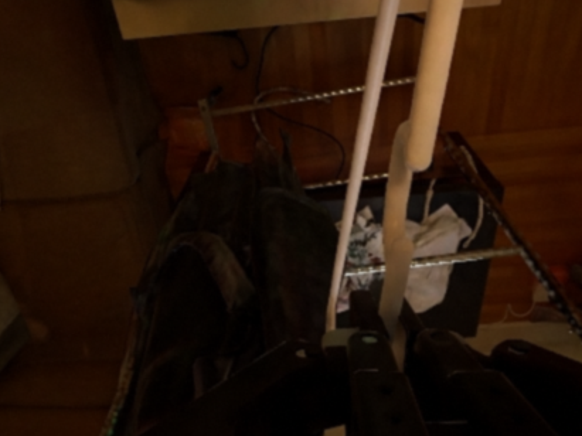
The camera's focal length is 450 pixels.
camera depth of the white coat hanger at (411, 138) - 110 mm.
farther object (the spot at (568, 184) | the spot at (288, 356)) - The spot at (568, 184).
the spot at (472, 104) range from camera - 1550 mm.
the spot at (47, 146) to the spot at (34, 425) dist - 918 mm.
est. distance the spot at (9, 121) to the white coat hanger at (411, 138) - 1279 mm.
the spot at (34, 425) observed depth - 1433 mm.
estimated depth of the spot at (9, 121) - 1153 mm.
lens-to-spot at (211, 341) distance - 581 mm.
